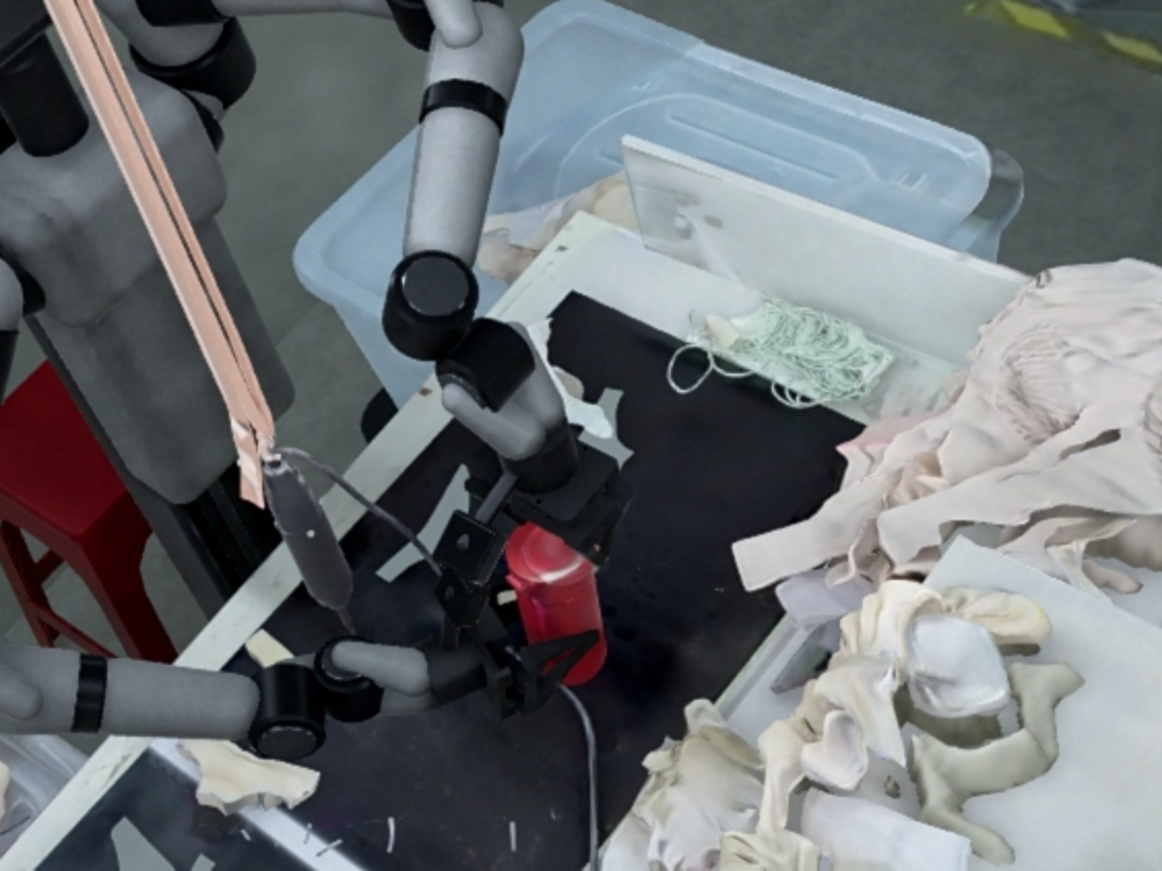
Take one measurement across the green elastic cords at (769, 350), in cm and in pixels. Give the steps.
Actual size ≈ 19.7 cm
Endpoints: (687, 339), (887, 367)
Size in pixels = √((887 − 687)² + (367 − 339)²) = 202 px
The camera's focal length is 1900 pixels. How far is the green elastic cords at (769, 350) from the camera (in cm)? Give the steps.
Distance from the camera = focal length × actual size ÷ size in pixels = 1900 × 19.7 ÷ 202 = 185.3 cm
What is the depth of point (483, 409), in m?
1.342
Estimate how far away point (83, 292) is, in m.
1.547
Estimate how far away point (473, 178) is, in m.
1.361
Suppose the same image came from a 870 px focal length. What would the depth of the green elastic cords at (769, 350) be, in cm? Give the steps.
Distance from the camera = focal length × actual size ÷ size in pixels = 870 × 19.7 ÷ 202 = 84.8 cm
